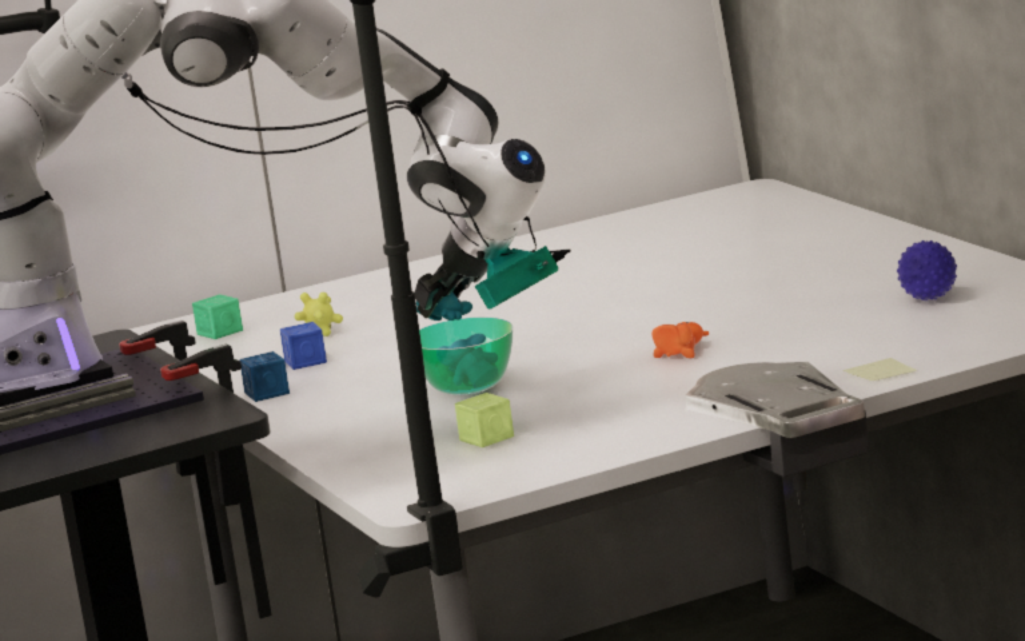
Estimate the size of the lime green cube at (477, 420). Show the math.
Actual size ~ 7.3 cm
Edges: (458, 423), (510, 416)
Size in pixels = sqrt((510 - 458)**2 + (423 - 416)**2) = 52 px
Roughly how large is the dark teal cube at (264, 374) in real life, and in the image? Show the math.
Actual size ~ 7.0 cm
Edges: (260, 354), (269, 399)
Size in pixels = sqrt((269 - 260)**2 + (399 - 354)**2) = 46 px
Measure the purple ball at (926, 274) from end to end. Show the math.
Actual size ~ 8.8 cm
Edges: (926, 240), (926, 300)
Size in pixels = 300 - 240 = 60 px
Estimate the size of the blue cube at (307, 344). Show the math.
Actual size ~ 6.5 cm
Edges: (283, 350), (324, 341)
Size in pixels = sqrt((324 - 283)**2 + (350 - 341)**2) = 42 px
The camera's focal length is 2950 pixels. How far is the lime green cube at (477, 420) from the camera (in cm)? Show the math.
Depth = focal length * actual size / size in pixels = 2950 * 7.3 / 52 = 414.1 cm
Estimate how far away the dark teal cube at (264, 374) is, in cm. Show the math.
Depth = focal length * actual size / size in pixels = 2950 * 7.0 / 46 = 448.9 cm
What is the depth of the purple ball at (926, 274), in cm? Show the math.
Depth = focal length * actual size / size in pixels = 2950 * 8.8 / 60 = 432.7 cm
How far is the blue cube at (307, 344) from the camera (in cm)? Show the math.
Depth = focal length * actual size / size in pixels = 2950 * 6.5 / 42 = 456.5 cm
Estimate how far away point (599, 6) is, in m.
5.011
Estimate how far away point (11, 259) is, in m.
3.954
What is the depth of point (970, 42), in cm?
448.6
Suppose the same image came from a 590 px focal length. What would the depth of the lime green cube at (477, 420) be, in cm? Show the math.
Depth = focal length * actual size / size in pixels = 590 * 7.3 / 52 = 82.8 cm
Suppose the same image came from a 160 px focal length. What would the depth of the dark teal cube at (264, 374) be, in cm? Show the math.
Depth = focal length * actual size / size in pixels = 160 * 7.0 / 46 = 24.3 cm
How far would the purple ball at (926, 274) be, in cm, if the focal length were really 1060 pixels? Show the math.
Depth = focal length * actual size / size in pixels = 1060 * 8.8 / 60 = 155.5 cm
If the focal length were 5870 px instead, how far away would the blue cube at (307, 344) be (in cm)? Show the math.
Depth = focal length * actual size / size in pixels = 5870 * 6.5 / 42 = 908.5 cm
